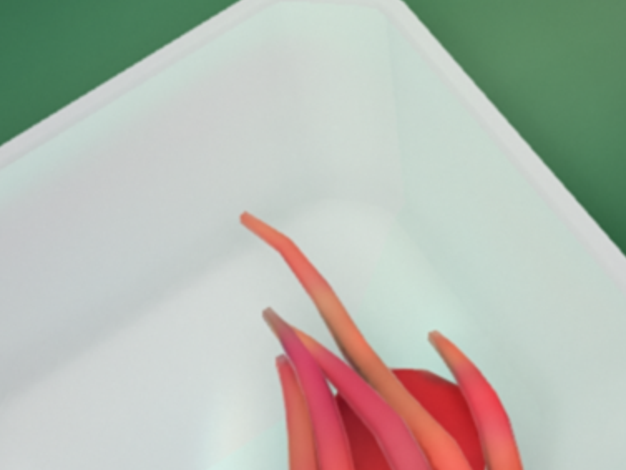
Estimate the distance from the camera to the spot at x=308, y=288. Measure in m.
Answer:
0.184
Quick one: depth of the spot at x=332, y=82, in m?
Answer:
0.188
In three-dimensional space, how far apart are the spot at x=396, y=323 and the spot at x=322, y=238, in m?
Answer:
0.017
How far does the camera sit from the spot at x=322, y=238, in m?
Answer:
0.194
Find the distance between the spot at x=324, y=324 and the camera. Measure in m.
Answer:
0.187
Please estimate how far the spot at x=324, y=324 lies from the spot at x=332, y=82. Measure in m.
Answer:
0.032
